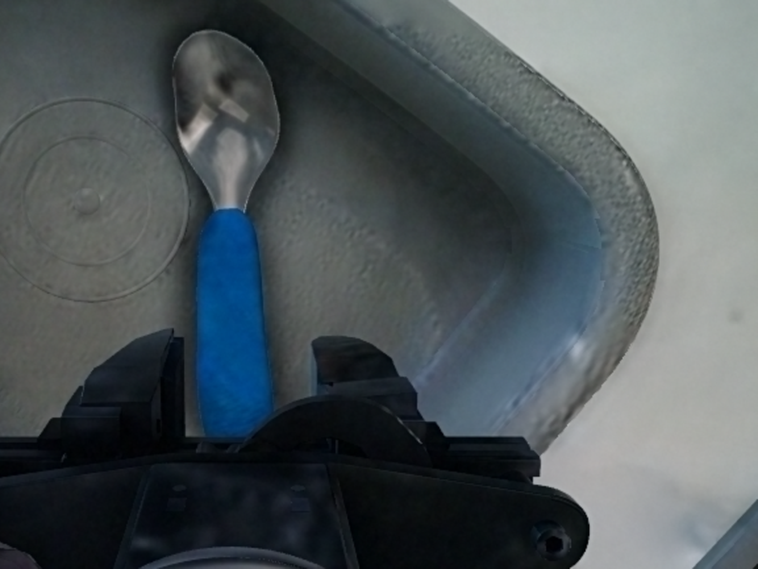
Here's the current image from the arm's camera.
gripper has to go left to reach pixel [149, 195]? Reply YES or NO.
YES

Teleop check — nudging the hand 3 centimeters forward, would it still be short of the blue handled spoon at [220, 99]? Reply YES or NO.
YES

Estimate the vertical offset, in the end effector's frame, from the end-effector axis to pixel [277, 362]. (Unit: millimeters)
In the end effector's frame, the vertical correction needed to align with pixel [277, 362] is 15 millimeters down.

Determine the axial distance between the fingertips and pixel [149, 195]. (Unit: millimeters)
About 75 millimeters, forward only.

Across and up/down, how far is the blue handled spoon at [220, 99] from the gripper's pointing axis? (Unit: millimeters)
Shift 8 millimeters to the left and 66 millimeters up.

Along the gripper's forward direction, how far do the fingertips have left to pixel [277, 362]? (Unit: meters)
0.076 meters or so.

